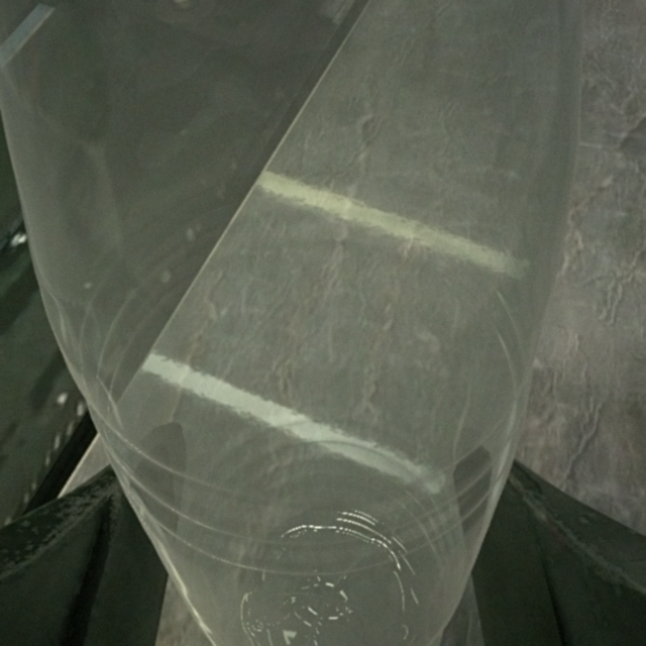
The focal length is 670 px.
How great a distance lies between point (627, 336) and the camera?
0.740ft

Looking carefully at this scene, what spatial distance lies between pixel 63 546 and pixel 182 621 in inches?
4.59

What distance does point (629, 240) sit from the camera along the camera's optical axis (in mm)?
242

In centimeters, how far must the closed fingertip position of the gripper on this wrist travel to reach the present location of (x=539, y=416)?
9.9

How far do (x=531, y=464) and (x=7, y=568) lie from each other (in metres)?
0.165

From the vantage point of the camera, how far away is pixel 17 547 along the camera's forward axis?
86mm

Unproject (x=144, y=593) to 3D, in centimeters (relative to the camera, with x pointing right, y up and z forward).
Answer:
(-3.2, -4.9, 12.2)

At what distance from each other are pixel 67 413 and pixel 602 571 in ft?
0.603

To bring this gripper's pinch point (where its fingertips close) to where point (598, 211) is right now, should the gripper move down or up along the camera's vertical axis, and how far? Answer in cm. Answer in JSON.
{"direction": "up", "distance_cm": 6.3}

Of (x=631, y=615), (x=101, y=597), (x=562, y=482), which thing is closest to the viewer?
(x=631, y=615)

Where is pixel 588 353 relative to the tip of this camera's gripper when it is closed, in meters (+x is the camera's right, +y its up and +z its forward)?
(0.089, 0.012, 0.079)

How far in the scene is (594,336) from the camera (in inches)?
8.89

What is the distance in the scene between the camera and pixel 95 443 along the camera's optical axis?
21.4 cm

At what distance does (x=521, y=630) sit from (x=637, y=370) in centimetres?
13.8

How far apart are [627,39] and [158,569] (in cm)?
27.9

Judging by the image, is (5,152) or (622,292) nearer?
(622,292)

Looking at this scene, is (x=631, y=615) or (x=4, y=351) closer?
(x=631, y=615)

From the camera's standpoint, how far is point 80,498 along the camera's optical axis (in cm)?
10.4

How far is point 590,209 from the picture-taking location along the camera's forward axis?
24.8 cm

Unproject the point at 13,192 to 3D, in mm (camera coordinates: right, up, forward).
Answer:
(-118, 50, 255)

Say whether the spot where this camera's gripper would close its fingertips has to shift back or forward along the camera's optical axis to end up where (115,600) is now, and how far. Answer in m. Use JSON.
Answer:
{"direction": "back", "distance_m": 0.040}

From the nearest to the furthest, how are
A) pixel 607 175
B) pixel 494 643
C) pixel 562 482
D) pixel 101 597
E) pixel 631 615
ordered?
pixel 631 615
pixel 101 597
pixel 494 643
pixel 562 482
pixel 607 175

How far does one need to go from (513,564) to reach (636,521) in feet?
0.358

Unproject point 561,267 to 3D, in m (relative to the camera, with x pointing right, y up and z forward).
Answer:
(0.085, 0.020, 0.238)

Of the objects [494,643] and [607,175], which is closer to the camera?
[494,643]

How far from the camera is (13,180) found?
25.7cm

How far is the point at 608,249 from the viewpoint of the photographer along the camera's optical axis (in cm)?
24.0
